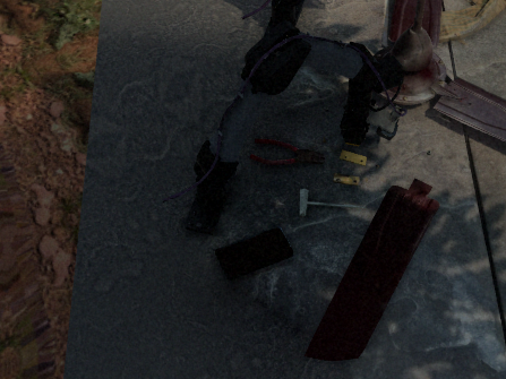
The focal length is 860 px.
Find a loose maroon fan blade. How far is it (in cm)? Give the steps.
Pixel: (358, 292)
Endpoints: (351, 262), (397, 286)
Span in the image = √((397 - 351)² + (286 - 262)²) = 52 px
Physical span ≈ 11.9 cm
Distance = focal length · physical span / span in the image = 860 · 11.9 / 52 = 196.8 cm
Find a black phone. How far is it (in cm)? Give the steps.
Pixel: (273, 246)
Endpoints: (220, 265), (287, 240)
Span in the image = √((287 - 220)² + (265 - 240)²) = 72 px
Physical span ≈ 16.5 cm
Distance = focal length · physical span / span in the image = 860 · 16.5 / 72 = 197.1 cm
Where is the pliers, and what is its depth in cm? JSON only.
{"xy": [315, 160], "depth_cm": 209.9}
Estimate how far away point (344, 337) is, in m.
1.858
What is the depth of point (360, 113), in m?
2.010
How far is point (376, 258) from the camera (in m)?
1.958
